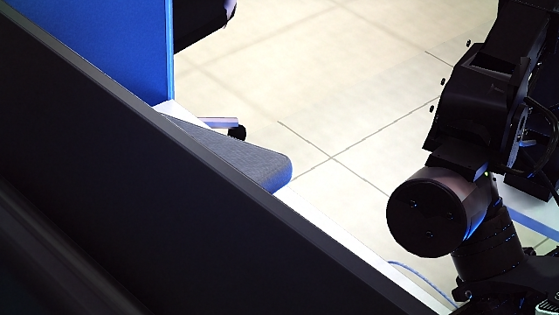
Give the 3D distance separating the surface at (31, 159) and the surface at (494, 303).
(A) 40.1 cm (B) 72.2 cm (C) 129.9 cm
Answer: (A)
Would you say the surface at (162, 34) or the surface at (11, 274) is farther from the camera?
(A) the surface at (162, 34) (B) the surface at (11, 274)
Answer: (A)
I want to know how far the surface at (31, 159) is from the camera.
(A) 55.5 cm (B) 117.2 cm (C) 26.3 cm
Answer: (A)
What's the depth to the surface at (223, 167)?
(A) 89.5 cm (B) 8.9 cm (C) 19.2 cm (D) 41.5 cm
Answer: (D)
Find the distance between the surface at (141, 290) and the camera.
(A) 51.6 cm (B) 31.7 cm
Answer: (A)
From this vantage point, how far off is the surface at (320, 268)?
(A) 22.4 cm (B) 38.4 cm
Answer: (B)
How far from the camera would you say the surface at (494, 303) is?
(A) 78.0 cm (B) 38.2 cm (C) 9.1 cm (D) 18.7 cm
Answer: (A)
What's the 3D distance the surface at (11, 274) to the surface at (141, 290)?
(A) 19.5 cm (B) 12.6 cm (C) 8.1 cm (D) 30.3 cm
Answer: (C)
